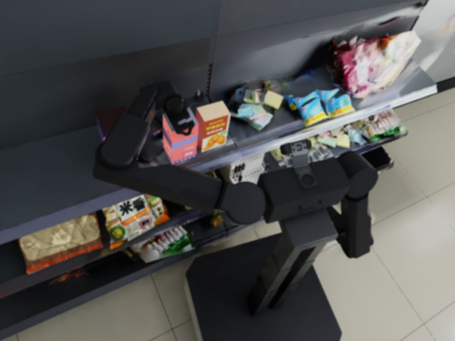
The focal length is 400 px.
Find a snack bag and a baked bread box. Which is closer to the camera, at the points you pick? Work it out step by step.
Snack bag: pixel (351, 74), depth: about 193.2 cm
Baked bread box: pixel (216, 137), depth: about 155.9 cm
Comparison: 155.9 < 193.2
Closer: baked bread box
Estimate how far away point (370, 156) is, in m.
2.63
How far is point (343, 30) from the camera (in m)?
1.91
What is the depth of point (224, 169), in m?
1.92
